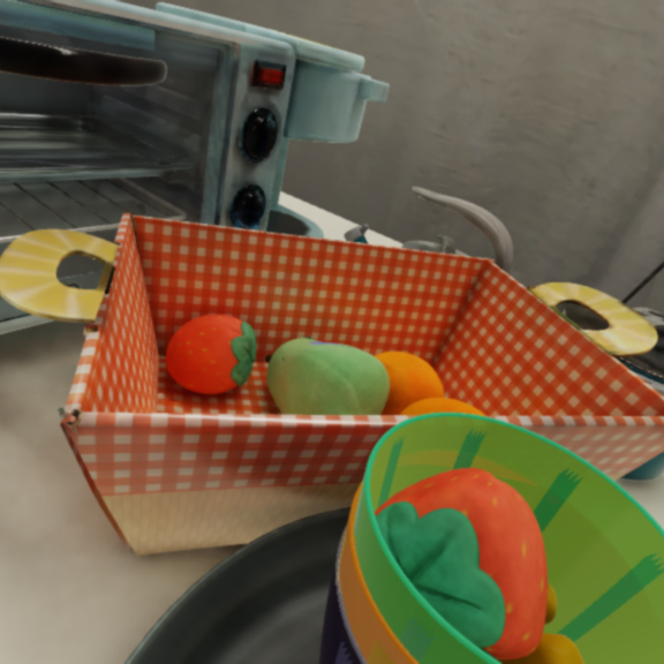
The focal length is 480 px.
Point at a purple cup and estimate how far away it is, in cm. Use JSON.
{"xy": [345, 651], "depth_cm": 11.6}
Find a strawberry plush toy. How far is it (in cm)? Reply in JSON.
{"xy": [208, 340], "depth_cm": 27.9}
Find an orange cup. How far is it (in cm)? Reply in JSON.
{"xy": [362, 621], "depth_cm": 10.9}
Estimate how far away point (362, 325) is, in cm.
34.8
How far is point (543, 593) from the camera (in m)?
0.116
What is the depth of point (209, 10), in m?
1.160
